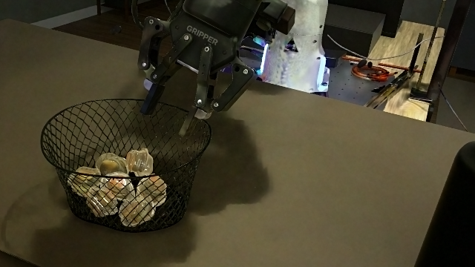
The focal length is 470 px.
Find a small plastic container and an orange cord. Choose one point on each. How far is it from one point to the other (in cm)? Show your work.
Small plastic container: pixel (145, 166), depth ≈ 62.5 cm
Orange cord: pixel (379, 70), depth ≈ 138.2 cm
Gap in the image plane ≈ 58.7 cm
Depth gap = 138.2 - 62.5 = 75.7 cm
Distance = sqrt(gap in the image plane^2 + depth gap^2) = sqrt(58.7^2 + 75.7^2) = 95.8 cm
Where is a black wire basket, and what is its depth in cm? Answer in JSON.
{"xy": [182, 210], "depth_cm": 59.0}
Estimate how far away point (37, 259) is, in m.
0.520
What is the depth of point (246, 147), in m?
0.773
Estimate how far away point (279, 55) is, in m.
1.122
